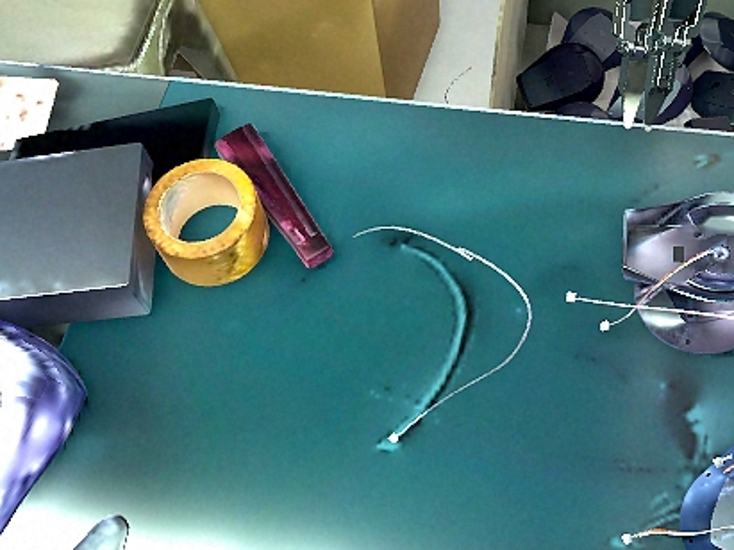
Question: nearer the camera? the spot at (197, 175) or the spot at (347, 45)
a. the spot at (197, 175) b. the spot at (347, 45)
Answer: a.

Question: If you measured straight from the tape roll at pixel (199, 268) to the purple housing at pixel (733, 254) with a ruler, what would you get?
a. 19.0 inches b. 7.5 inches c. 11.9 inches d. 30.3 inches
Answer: a.

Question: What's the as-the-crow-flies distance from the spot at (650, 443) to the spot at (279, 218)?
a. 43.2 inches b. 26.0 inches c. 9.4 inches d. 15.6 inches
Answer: d.

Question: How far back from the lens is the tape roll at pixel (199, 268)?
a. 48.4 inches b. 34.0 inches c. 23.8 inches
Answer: b.

